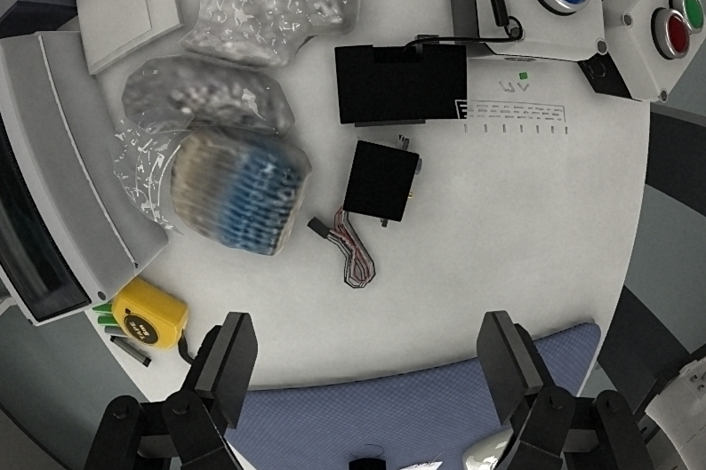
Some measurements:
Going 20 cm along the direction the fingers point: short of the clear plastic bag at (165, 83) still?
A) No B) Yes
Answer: A
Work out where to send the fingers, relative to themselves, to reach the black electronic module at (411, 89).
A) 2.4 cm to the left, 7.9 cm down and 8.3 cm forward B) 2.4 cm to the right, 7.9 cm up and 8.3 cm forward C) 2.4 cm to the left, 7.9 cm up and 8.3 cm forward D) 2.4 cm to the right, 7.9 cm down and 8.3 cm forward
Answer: B
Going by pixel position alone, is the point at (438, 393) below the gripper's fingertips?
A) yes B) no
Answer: A
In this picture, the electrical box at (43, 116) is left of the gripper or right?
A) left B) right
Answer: A
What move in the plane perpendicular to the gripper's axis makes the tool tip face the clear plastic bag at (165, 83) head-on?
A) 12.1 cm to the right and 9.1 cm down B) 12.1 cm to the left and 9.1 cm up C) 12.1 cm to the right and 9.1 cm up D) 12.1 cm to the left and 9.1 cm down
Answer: B
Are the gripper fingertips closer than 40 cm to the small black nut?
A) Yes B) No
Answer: A
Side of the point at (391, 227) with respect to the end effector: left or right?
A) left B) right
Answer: B
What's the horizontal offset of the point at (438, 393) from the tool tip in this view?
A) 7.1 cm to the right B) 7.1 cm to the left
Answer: A
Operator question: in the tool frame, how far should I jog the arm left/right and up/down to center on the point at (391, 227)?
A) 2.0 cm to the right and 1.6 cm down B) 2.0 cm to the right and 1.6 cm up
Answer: A
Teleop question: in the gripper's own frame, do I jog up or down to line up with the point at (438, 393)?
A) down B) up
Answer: A
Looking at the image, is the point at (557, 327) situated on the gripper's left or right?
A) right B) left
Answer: A
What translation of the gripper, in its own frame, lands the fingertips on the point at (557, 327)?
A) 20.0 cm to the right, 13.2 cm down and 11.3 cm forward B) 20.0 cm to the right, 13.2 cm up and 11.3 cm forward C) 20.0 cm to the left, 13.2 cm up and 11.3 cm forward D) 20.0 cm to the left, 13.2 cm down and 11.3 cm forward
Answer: A
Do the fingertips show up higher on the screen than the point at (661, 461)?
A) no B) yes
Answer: B
